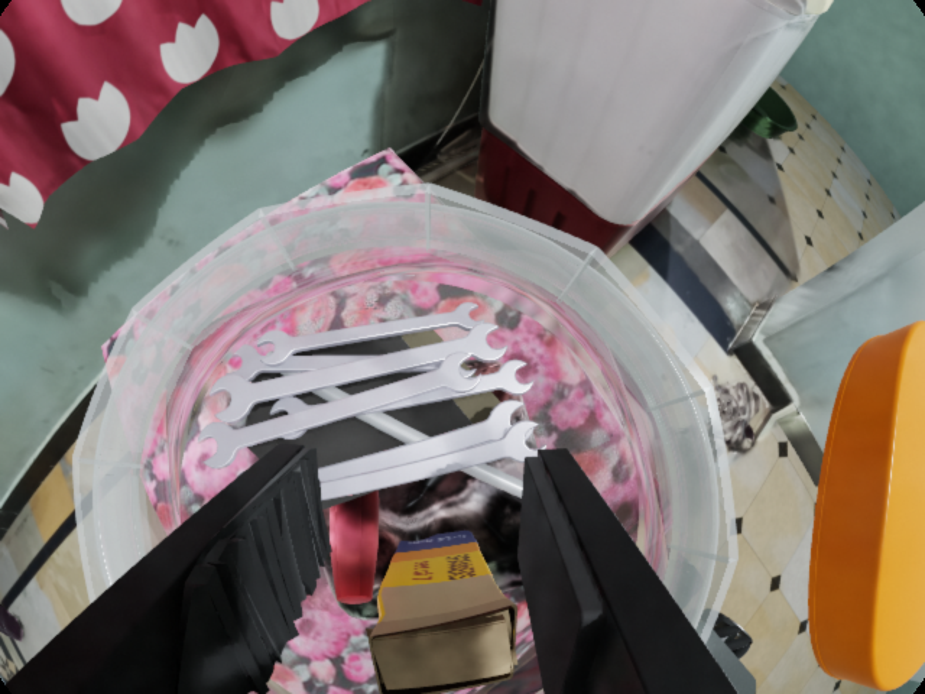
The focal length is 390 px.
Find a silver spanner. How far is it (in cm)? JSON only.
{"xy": [470, 433], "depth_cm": 11.3}
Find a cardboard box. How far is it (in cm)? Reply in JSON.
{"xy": [434, 605], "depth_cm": 8.7}
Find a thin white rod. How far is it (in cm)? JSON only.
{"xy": [382, 422], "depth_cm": 11.6}
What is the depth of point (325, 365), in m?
0.12
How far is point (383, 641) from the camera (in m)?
0.07
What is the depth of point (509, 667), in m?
0.07
